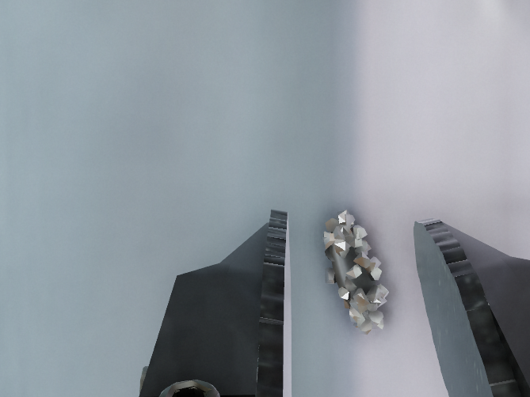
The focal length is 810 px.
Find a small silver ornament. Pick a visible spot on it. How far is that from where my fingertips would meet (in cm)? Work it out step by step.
Where the fingertips would meet: at (350, 235), depth ≈ 13.5 cm
Small silver ornament: at (356, 261), depth ≈ 16.2 cm
Ahead = object depth - fingertip depth = 16.2 - 13.5 = 2.7 cm
Right of the fingertips ≈ 0.5 cm
Down from the fingertips ≈ 1.0 cm
Distance = √(ahead² + right² + down²) = √(2.7² + 0.5² + 1.0²) = 2.9 cm
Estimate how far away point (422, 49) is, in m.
0.168
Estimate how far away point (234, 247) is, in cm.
16.7
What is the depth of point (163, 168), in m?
0.169
